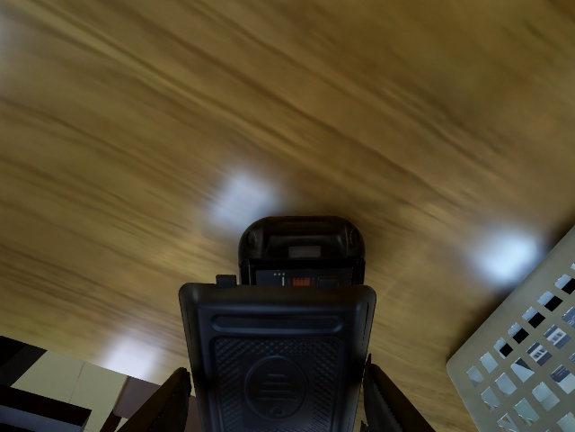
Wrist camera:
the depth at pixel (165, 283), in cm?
15.5 cm from the camera.

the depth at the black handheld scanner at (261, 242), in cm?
12.2 cm from the camera.

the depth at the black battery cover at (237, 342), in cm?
7.8 cm from the camera.

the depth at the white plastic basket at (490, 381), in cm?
15.1 cm from the camera.

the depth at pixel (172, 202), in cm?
13.8 cm from the camera.

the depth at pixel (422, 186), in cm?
14.1 cm from the camera.

